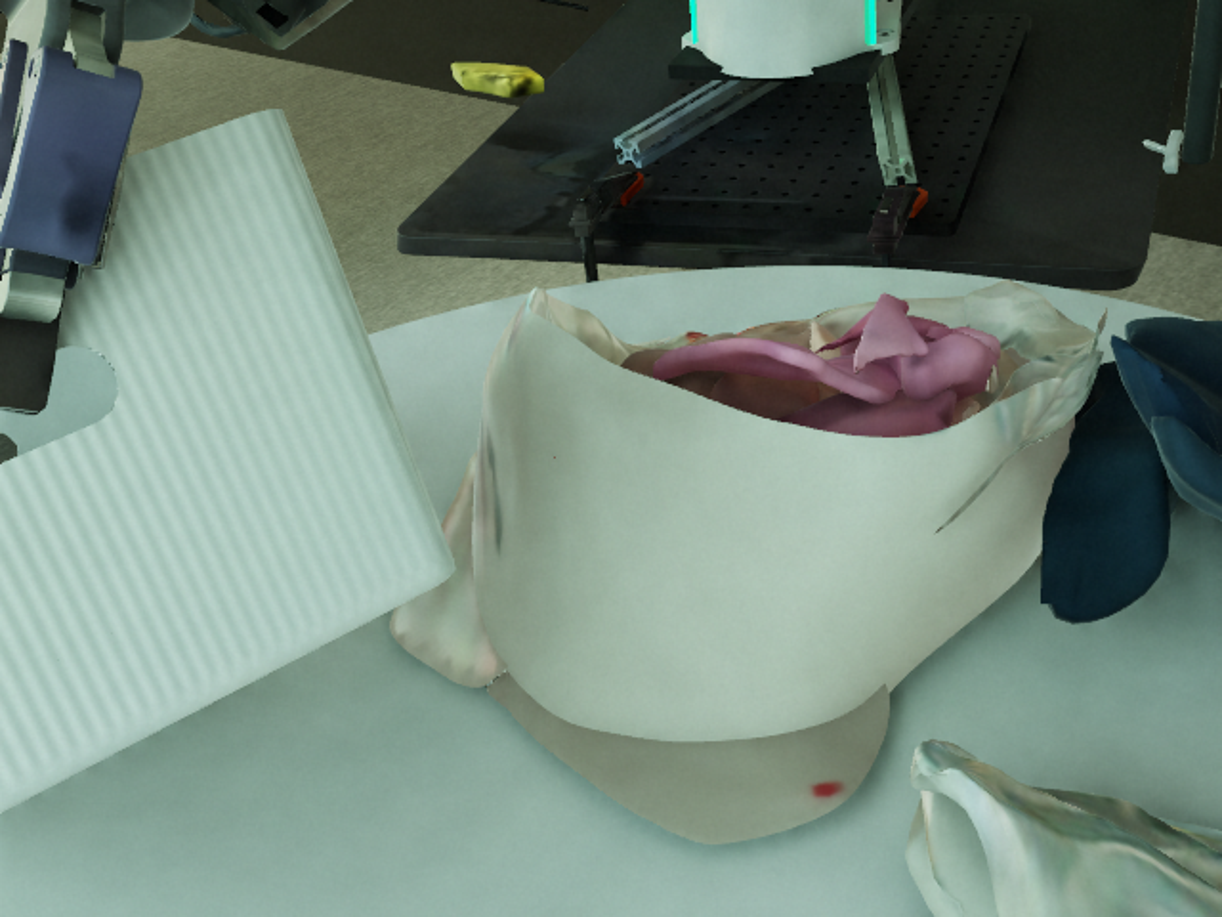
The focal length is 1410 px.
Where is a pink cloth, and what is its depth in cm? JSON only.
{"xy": [890, 379], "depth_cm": 73.8}
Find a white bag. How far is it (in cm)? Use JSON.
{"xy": [720, 644], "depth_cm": 64.2}
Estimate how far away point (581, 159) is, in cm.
127.4
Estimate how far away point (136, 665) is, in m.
0.445
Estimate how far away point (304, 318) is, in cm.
47.2
